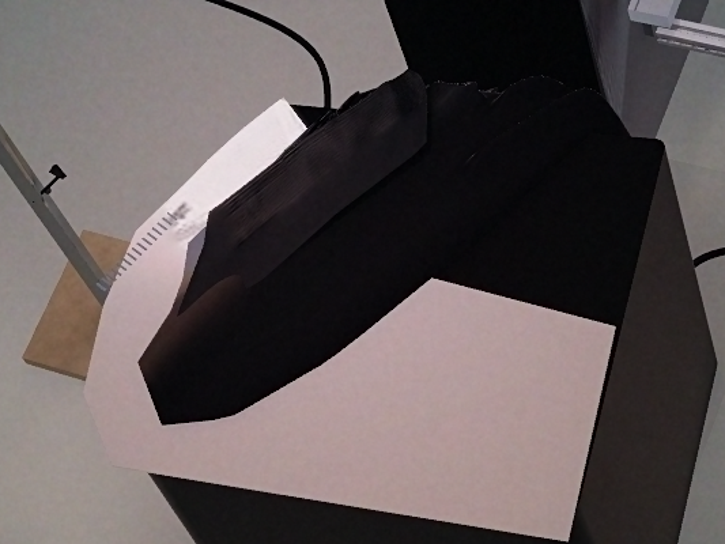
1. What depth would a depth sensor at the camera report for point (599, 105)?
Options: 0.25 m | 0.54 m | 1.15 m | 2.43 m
2.43 m
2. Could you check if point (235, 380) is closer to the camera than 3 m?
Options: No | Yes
Yes
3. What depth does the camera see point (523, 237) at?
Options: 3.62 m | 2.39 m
2.39 m
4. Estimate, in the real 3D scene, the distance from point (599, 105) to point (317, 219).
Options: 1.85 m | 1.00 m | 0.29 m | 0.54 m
0.29 m
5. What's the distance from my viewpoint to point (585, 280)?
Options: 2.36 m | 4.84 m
2.36 m
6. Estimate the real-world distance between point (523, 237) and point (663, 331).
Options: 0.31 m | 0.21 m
0.21 m
